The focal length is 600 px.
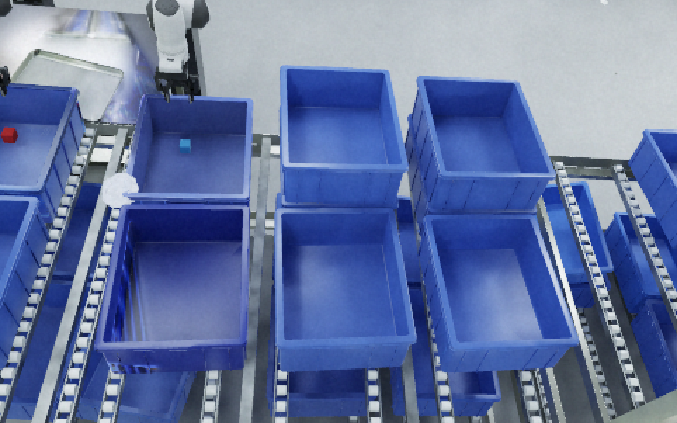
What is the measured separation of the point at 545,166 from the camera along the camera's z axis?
72.38 inches

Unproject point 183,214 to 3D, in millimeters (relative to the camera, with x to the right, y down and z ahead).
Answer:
(-460, 9, 1824)

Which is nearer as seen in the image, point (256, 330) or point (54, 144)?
point (256, 330)

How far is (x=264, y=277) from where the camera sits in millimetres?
2757

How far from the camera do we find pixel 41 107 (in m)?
2.138

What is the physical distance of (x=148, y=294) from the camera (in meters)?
1.799

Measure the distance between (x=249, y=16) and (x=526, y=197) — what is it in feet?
7.736

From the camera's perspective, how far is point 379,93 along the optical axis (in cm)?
211.3

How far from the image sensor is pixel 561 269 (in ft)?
6.668

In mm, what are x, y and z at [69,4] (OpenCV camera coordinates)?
(-1513, -1164, 3531)

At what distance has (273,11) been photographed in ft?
12.050

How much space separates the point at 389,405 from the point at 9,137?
1.742 meters

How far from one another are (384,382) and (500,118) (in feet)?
3.934

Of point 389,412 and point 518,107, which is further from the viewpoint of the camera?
point 389,412

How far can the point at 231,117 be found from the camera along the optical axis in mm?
2189

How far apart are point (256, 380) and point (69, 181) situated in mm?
1068

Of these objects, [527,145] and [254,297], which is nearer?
[254,297]
